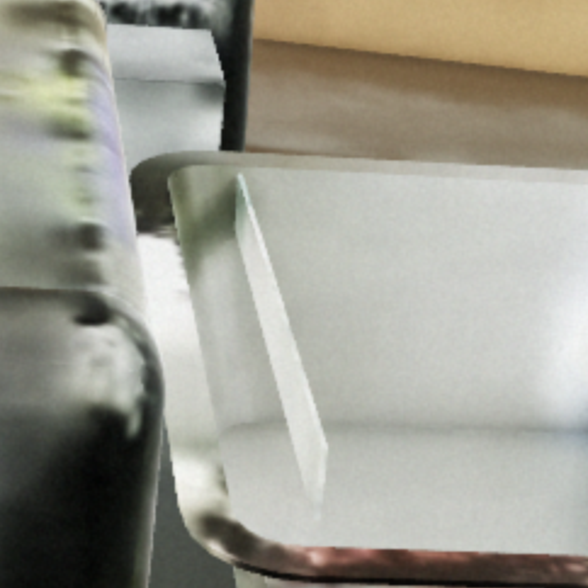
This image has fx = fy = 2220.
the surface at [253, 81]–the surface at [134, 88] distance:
0.381 m
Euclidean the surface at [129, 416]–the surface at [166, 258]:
0.256 m
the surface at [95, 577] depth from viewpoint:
0.599 m
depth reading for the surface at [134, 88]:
0.941 m
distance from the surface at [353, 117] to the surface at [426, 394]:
0.365 m
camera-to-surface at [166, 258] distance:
0.835 m
